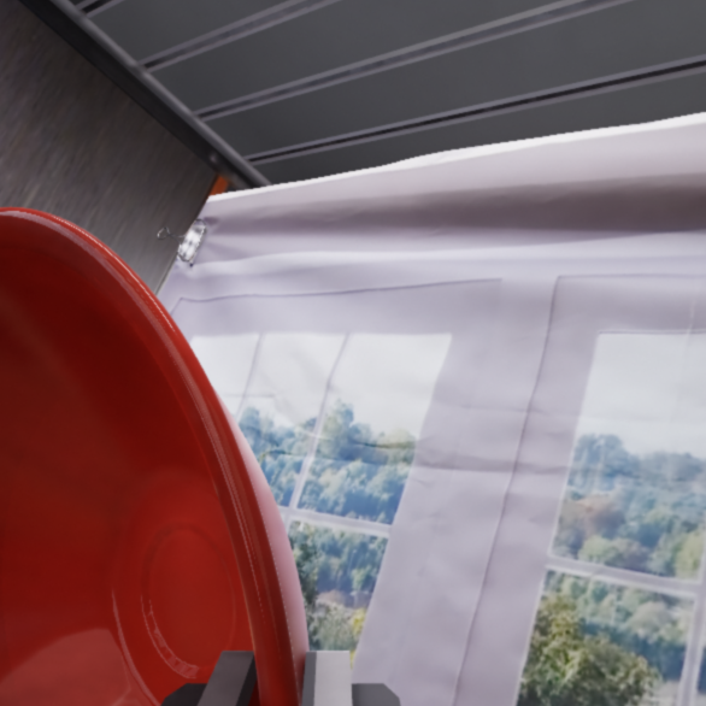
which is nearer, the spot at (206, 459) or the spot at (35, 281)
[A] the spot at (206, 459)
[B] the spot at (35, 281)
A

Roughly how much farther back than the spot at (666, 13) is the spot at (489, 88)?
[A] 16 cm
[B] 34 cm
B

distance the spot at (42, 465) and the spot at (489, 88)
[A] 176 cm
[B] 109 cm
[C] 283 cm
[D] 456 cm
A

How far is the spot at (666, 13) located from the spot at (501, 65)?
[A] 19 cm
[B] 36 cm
B

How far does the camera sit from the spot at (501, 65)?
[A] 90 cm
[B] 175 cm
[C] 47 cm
B

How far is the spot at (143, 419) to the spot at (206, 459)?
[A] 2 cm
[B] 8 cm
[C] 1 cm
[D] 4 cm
B

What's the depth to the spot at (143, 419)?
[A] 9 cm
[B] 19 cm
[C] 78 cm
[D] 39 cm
B

